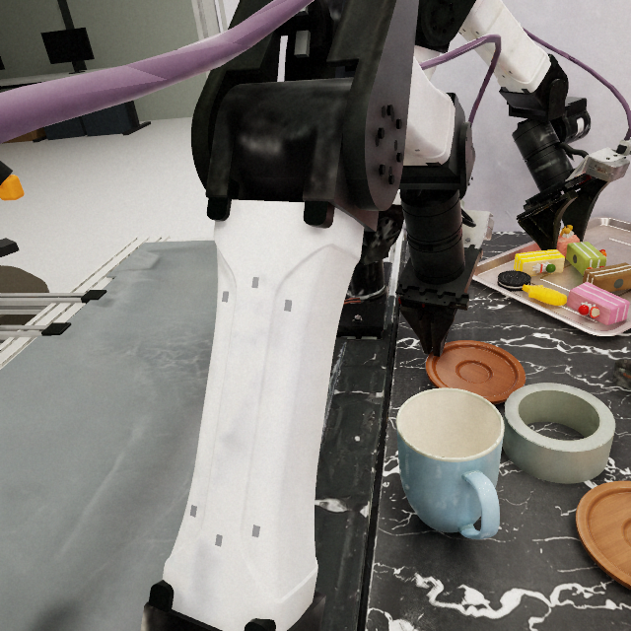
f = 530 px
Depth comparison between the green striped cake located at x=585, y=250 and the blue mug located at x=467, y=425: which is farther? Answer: green striped cake
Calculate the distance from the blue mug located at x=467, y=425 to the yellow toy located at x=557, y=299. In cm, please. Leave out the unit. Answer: 35.5
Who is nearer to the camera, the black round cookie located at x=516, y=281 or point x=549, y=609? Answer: point x=549, y=609
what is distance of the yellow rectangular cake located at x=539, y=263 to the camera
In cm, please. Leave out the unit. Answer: 81.6
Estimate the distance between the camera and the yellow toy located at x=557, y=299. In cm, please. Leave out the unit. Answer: 73.6
